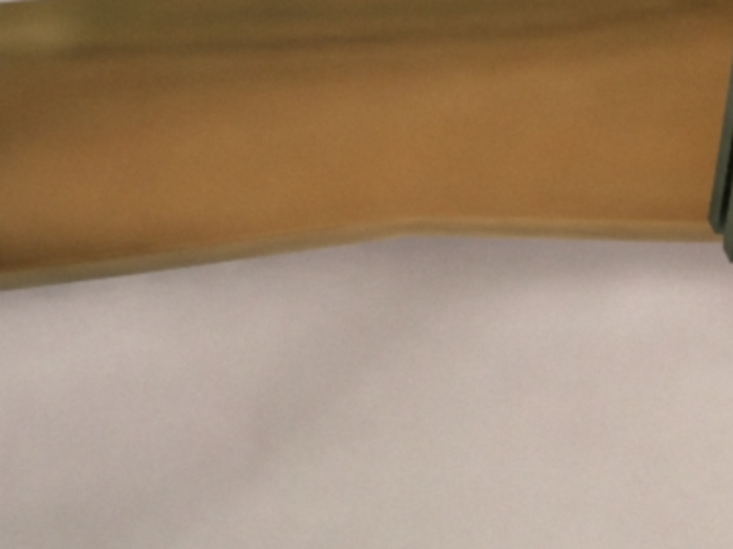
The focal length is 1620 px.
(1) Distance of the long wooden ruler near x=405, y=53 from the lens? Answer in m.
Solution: 0.112 meters.
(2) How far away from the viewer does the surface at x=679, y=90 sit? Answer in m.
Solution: 0.114 meters.
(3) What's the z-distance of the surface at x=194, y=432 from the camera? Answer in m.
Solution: 0.135 meters.
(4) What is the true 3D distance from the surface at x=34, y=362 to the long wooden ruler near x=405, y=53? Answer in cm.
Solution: 4.2 centimeters.
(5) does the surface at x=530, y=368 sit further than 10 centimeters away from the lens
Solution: Yes.
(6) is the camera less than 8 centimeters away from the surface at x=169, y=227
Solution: No.
